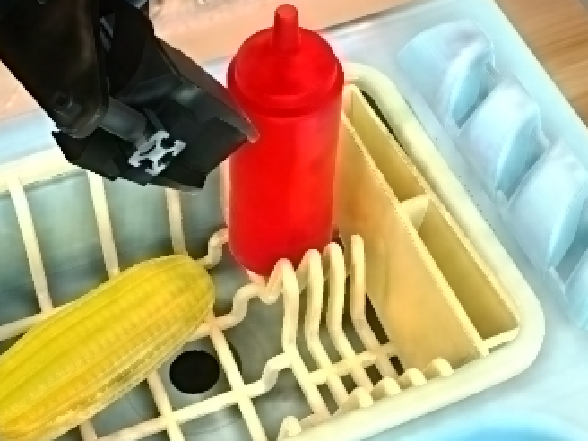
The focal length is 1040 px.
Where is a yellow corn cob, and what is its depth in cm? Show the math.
Position in the image: (29, 402)
Edge pixels: (66, 305), (125, 394)
Apparent span = √((125 − 66)² + (394 − 305)²) = 107 px
Physical span ≈ 3.4 cm
Distance from the camera = focal length × physical span ÷ apparent span = 1040 × 3.4 ÷ 107 = 33.0 cm
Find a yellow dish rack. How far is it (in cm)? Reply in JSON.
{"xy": [447, 346], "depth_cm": 31.4}
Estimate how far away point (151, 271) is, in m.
0.34
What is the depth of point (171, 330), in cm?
33.5
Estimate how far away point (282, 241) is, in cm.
33.9
